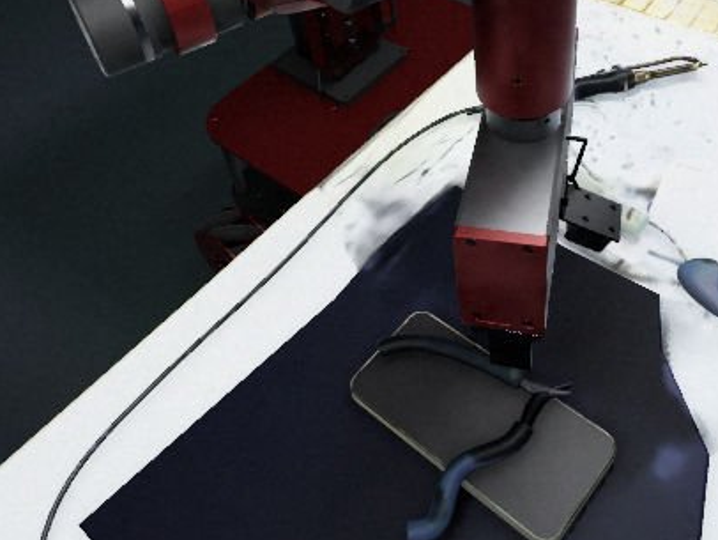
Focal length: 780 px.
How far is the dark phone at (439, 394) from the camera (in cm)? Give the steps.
Actual span ≈ 8.9 cm
Opposite edges: (390, 355), (495, 439)
Apparent span = √((495 - 390)² + (439 - 355)²) = 134 px
Distance from the camera = focal length · actual span / apparent span = 780 · 8.9 / 134 = 51.8 cm
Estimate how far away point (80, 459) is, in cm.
52.2
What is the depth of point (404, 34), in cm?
145.6
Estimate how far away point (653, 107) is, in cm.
69.2
